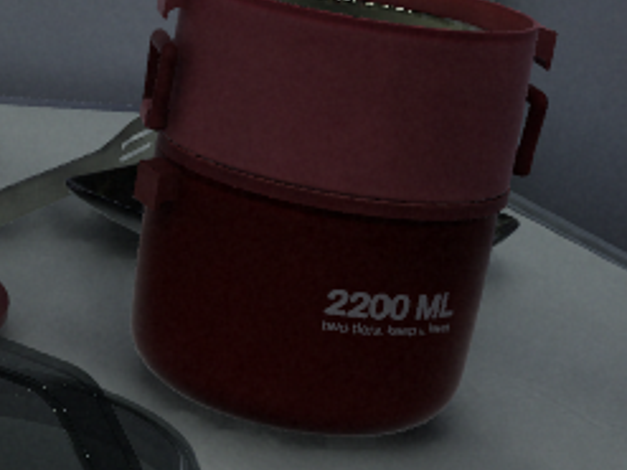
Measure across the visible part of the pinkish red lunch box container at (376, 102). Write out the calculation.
Actual size ≈ 16.5 cm
Edge pixels: (150, 48), (545, 117)
Size in the image = √((545 − 150)² + (117 − 48)²) = 401 px
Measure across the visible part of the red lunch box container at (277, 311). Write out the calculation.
Actual size ≈ 14.0 cm
Edge pixels: (134, 267), (472, 340)
Size in the image = √((472 − 134)² + (340 − 267)²) = 346 px
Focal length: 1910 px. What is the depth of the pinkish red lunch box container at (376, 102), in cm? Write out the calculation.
Depth = focal length × actual size ÷ size in the image = 1910 × 16.5 ÷ 401 = 78.6 cm
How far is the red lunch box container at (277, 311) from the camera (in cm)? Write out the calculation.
Depth = focal length × actual size ÷ size in the image = 1910 × 14.0 ÷ 346 = 77.3 cm
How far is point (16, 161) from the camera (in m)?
1.13
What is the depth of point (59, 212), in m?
1.04
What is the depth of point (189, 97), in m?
0.76
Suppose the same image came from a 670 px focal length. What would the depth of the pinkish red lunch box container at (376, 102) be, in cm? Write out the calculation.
Depth = focal length × actual size ÷ size in the image = 670 × 16.5 ÷ 401 = 27.6 cm
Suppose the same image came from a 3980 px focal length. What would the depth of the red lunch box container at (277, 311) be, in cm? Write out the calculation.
Depth = focal length × actual size ÷ size in the image = 3980 × 14.0 ÷ 346 = 161.0 cm
